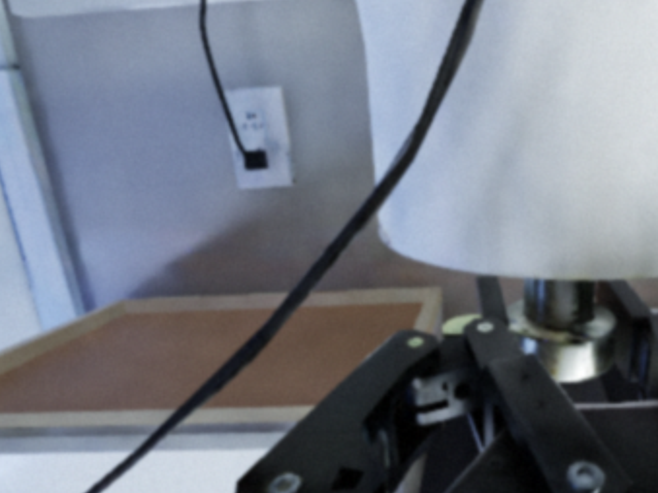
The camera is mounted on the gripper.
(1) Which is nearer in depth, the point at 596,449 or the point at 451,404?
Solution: The point at 596,449.
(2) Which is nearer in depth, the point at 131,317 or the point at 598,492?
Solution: The point at 598,492.
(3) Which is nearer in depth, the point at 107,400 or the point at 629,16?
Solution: The point at 629,16.
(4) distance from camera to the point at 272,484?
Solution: 0.082 meters.
